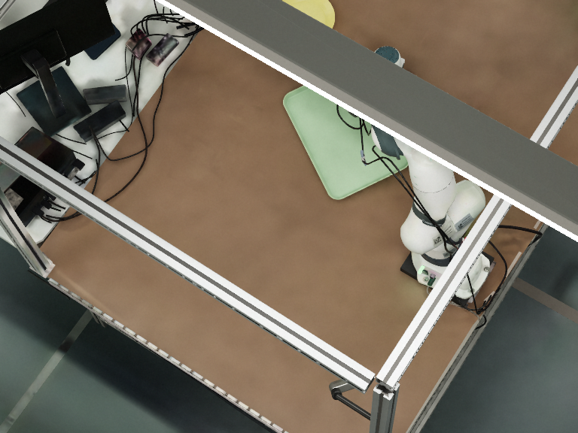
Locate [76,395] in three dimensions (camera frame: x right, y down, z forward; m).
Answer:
(-0.709, 0.596, 5.011)

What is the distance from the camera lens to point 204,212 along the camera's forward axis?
444.4 cm

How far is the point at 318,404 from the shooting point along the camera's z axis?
423.8cm

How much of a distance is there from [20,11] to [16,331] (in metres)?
1.11

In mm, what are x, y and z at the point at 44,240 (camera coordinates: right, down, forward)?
(-726, 70, 4457)

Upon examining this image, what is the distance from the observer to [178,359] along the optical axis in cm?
429.7

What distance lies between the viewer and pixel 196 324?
4330 millimetres

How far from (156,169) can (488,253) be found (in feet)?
3.34

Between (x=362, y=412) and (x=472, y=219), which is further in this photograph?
(x=472, y=219)

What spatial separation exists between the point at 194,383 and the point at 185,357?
28.64 inches

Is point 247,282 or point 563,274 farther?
point 563,274

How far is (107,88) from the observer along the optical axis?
4571 millimetres

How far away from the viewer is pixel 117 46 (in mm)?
4647

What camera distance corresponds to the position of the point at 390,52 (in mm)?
4160

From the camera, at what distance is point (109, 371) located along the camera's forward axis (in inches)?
198.16

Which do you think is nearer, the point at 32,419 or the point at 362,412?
the point at 362,412

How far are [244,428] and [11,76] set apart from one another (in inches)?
55.75
